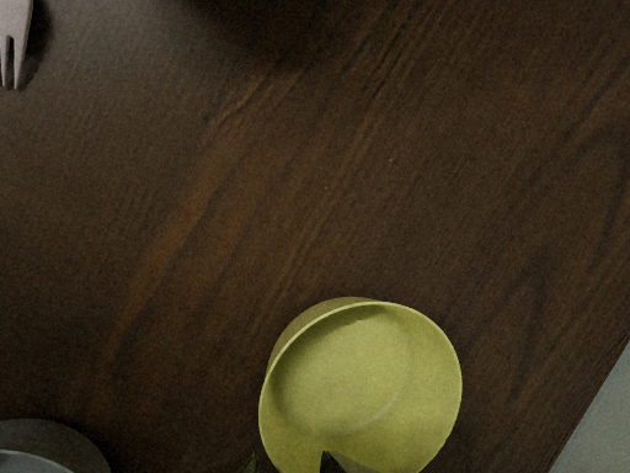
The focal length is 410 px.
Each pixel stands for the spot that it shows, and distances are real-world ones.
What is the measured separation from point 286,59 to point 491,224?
0.174 metres

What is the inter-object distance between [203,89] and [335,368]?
0.191m

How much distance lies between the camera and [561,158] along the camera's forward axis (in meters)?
0.288

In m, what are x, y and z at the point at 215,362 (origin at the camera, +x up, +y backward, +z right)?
(-0.079, -0.253, -0.062)

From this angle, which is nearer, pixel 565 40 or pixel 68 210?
pixel 68 210

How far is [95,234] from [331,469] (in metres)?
0.172

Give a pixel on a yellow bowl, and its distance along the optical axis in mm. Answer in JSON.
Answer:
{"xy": [318, 377], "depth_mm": 267}

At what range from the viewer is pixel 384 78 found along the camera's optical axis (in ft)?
0.815

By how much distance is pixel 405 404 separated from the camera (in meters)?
0.274

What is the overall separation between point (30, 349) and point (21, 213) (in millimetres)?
78

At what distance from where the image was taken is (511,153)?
0.912 ft

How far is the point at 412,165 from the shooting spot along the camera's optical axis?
26.3cm

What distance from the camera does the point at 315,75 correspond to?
238mm

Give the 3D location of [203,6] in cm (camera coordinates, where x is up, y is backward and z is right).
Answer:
(12.5, -21.8, -6.1)

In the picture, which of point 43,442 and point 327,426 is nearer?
point 43,442

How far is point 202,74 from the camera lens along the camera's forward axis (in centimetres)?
22.3

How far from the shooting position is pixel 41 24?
200 millimetres

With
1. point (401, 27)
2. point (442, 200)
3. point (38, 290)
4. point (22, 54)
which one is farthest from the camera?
point (442, 200)
